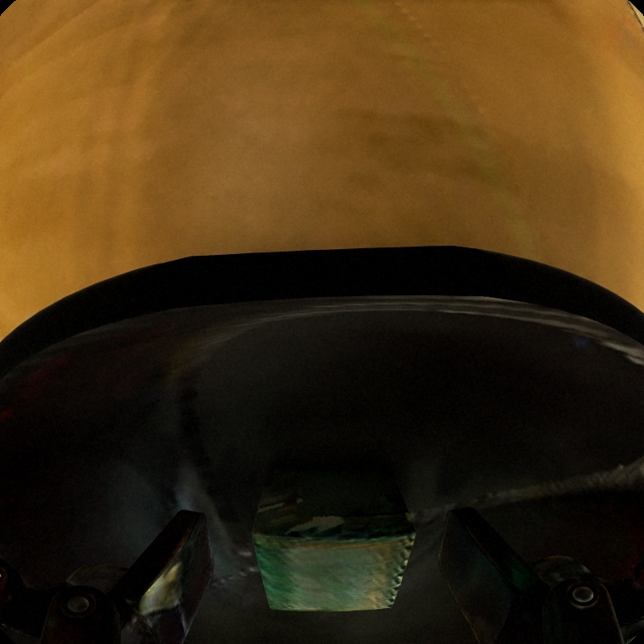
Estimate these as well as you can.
### left or right to line up w/ the point at (289, 412)? Answer in a sentence.
Relative to my fingers, the point at (289, 412) is on my left.

### Along the approach vector, what's the offset from the TCP to the point at (277, 459)? Answer in a sentence.
The approach-axis offset between the TCP and the point at (277, 459) is 1.2 cm.

### In the gripper's own coordinates, how far up or down is the point at (277, 459) from its approach axis? Answer in a sentence.
In the gripper frame, the point at (277, 459)'s up/down displacement from the approach line is 1.9 cm up.

### Distance from the end of the fingers to the point at (11, 321), please. Answer in a sentence.
Measured at the fingertips, my distance to the point at (11, 321) is 14.4 cm.

### Tell me how much farther the gripper must advance to line up with the point at (289, 412). Answer in a sentence.
The fingertips would draw level with the point at (289, 412) after a forward move of 0.7 cm.

### Is the point at (277, 459) located at the right of the gripper, in this picture?
nope

